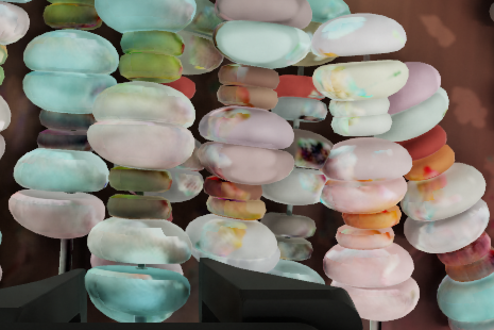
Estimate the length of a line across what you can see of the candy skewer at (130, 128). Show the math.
Physical size ≈ 2.6 cm
Edges: (89, 127), (189, 131)
Size in the image = √((189 - 89)² + (131 - 127)²) = 100 px
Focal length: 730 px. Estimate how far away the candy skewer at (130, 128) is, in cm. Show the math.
Depth = focal length × physical size / size in the image = 730 × 2.6 / 100 = 19.0 cm
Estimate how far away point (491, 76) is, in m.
0.252
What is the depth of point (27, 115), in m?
0.222
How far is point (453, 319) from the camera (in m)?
0.244
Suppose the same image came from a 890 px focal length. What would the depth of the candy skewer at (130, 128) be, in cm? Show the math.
Depth = focal length × physical size / size in the image = 890 × 2.6 / 100 = 23.1 cm
